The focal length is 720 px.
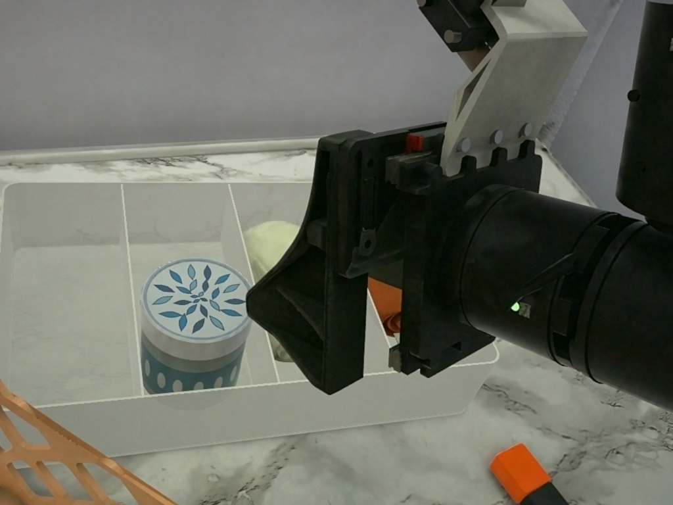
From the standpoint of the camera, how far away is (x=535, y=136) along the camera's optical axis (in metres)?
0.293

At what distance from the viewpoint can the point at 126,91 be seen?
56.6 centimetres

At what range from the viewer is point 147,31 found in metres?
0.537

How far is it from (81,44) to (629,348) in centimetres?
45.0

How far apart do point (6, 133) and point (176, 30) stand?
15.3cm

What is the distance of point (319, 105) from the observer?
64.8cm

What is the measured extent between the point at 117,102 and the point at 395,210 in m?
0.373

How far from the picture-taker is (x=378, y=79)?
652 millimetres

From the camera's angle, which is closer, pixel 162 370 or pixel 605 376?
pixel 605 376

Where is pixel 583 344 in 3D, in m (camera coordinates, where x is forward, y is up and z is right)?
(0.231, -0.029, 0.080)

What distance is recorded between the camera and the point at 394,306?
48.2 cm

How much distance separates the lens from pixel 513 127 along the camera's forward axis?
27.5 centimetres

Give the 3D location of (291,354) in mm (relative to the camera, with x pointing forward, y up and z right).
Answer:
(304, -43, -19)

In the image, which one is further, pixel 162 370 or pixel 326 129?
pixel 326 129

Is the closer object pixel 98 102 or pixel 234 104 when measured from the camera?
pixel 98 102

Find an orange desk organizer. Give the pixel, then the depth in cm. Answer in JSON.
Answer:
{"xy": [60, 452], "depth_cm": 30.8}

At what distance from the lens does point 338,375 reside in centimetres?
28.1

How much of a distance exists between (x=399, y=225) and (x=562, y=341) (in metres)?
0.073
